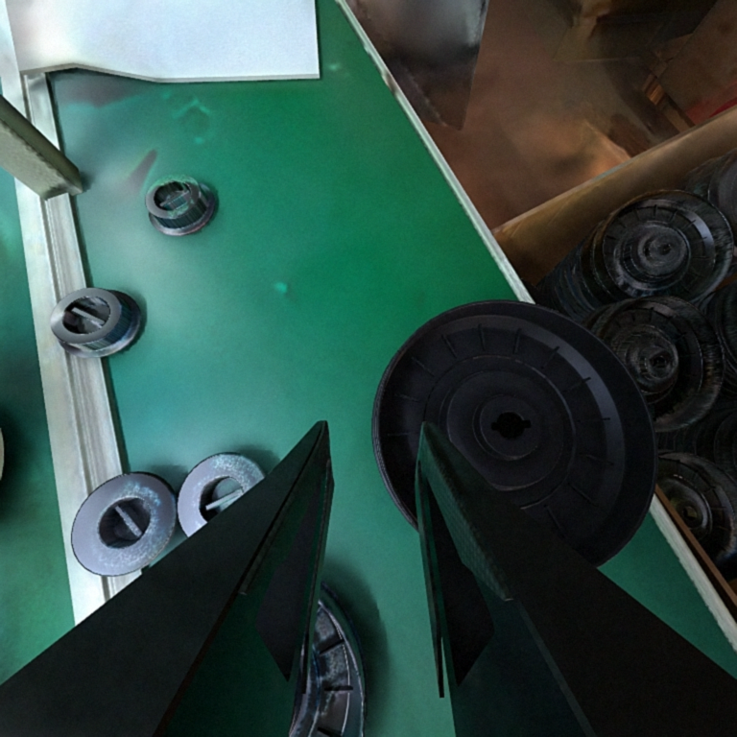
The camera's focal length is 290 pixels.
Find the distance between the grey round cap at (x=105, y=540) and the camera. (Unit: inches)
7.0

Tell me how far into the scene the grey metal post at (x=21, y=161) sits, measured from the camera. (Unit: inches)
9.2

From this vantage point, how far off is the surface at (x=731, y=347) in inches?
12.1

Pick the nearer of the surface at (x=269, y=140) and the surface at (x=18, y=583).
surface at (x=18, y=583)

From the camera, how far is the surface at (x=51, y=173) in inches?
9.7

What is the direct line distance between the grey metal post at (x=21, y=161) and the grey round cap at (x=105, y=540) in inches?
11.8

